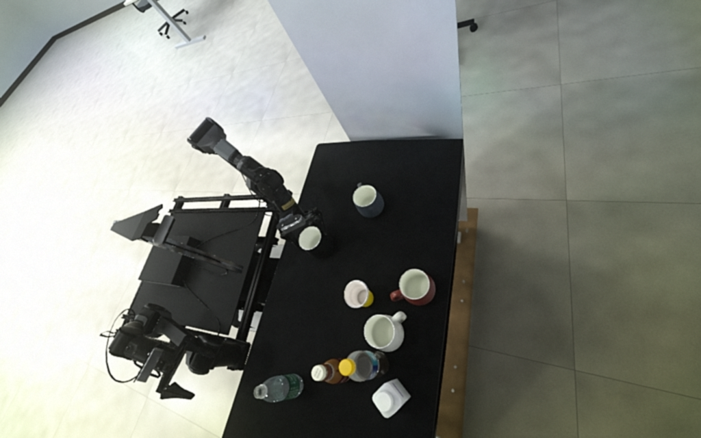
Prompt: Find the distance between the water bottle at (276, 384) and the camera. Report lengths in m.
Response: 0.724 meters

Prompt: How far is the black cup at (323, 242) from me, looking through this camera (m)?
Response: 0.919 meters

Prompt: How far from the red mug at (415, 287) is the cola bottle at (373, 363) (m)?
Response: 0.259 meters

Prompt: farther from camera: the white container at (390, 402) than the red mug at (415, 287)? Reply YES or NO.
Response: NO

